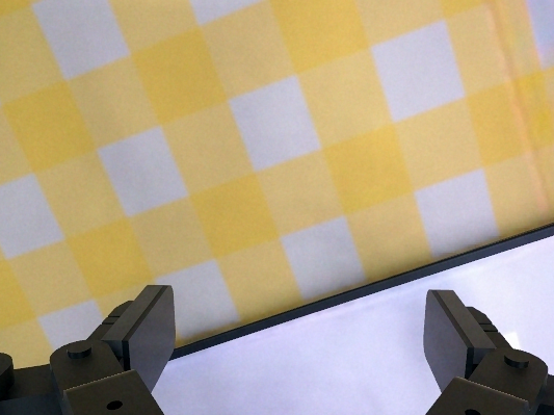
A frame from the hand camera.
From the jaws, how far left or right is point column 241, row 395?
=> Left by 2.5 cm
How far forward must the end effector still travel before its fingertips draw level with point column 241, row 395?
=> 3.9 cm
camera image wise should i go up or down to be aiming at point column 241, row 395
=> Down
How far is it, along the gripper's heading, from the fingertips to point column 232, row 311?
=> 4.4 cm
Does point column 232, row 311 lie left or right of the jaws?
=> Left
